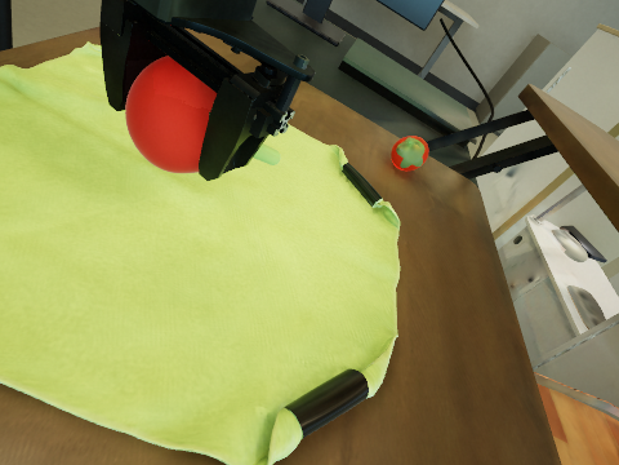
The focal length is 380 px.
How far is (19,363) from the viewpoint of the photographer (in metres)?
0.139

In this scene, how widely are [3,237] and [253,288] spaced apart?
11.8 centimetres

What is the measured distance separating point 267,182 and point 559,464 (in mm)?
263

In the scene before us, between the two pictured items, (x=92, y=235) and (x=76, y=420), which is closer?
(x=76, y=420)

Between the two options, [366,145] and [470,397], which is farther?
[366,145]

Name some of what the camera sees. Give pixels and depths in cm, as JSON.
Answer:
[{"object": "red toy radish", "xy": [164, 84], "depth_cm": 15.3}, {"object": "red toy strawberry", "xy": [406, 151], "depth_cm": 40.1}, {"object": "long grey-green slab", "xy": [451, 116], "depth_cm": 92.4}]

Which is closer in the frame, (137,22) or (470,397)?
(137,22)

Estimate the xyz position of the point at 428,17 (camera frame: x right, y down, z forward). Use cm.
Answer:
(30.0, -54.1, 95.6)

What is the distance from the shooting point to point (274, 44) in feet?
0.461

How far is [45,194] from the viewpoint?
0.192 meters

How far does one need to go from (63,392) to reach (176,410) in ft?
0.136

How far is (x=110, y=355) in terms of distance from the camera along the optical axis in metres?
0.156

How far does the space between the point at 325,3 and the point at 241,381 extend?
1.075 metres

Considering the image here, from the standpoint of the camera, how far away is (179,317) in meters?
0.181

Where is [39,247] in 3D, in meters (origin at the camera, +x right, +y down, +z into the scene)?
(-0.124, 0.007, 0.173)

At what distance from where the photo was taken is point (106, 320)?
6.47 inches

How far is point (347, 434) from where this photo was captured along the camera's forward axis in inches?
7.18

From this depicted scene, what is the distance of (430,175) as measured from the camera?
455 millimetres
